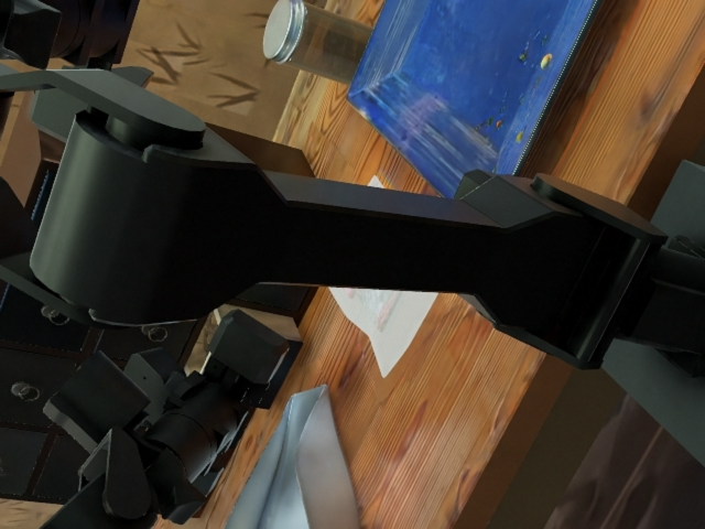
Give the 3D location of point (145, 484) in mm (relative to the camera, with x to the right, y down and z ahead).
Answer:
(-157, 167, 798)

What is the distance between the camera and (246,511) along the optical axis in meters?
1.04

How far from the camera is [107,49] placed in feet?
2.29

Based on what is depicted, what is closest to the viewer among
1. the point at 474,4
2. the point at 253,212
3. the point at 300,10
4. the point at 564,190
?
the point at 253,212

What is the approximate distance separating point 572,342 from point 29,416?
651mm

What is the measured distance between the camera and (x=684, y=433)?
60.7 centimetres

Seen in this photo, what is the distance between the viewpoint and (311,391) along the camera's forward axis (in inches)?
40.16

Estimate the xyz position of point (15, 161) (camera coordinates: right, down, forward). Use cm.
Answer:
(-32.0, -9.8, 99.7)

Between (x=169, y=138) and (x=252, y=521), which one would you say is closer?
(x=169, y=138)

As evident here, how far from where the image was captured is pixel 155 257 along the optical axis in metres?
0.38

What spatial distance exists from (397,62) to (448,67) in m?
0.09

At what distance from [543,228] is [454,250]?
0.06m

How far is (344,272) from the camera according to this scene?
463 millimetres

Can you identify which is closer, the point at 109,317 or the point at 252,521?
the point at 109,317

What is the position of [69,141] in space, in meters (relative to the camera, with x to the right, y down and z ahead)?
(-0.101, -0.044, 0.374)

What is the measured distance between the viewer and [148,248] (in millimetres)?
374

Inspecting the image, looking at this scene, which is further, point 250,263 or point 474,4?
point 474,4

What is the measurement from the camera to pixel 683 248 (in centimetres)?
61.8

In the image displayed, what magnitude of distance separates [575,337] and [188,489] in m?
0.39

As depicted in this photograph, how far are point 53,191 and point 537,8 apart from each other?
51.8 centimetres

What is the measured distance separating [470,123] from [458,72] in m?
0.06

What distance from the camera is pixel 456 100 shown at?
877mm

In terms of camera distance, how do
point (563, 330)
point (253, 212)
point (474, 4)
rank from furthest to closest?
point (474, 4) → point (563, 330) → point (253, 212)
